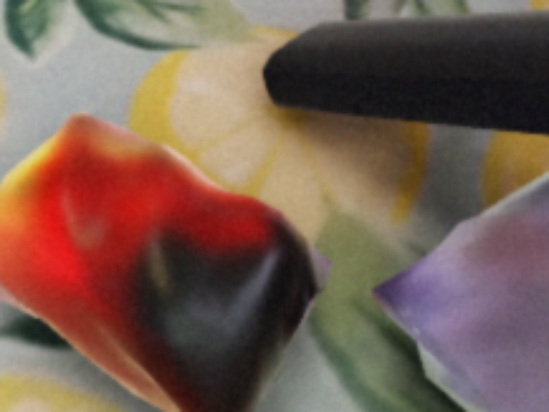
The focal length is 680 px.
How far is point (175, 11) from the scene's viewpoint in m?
0.19

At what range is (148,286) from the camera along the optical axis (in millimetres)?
103

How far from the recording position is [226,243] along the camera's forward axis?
0.360ft

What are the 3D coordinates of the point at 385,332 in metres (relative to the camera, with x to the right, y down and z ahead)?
(0.020, 0.024, 0.144)

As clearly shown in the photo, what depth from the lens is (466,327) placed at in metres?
0.11

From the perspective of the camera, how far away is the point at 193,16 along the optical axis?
0.609 ft

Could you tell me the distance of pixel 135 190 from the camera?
4.36 inches

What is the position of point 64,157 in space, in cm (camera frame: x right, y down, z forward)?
(-3.6, -0.8, 11.2)

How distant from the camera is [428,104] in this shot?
131mm

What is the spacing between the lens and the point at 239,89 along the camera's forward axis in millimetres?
173
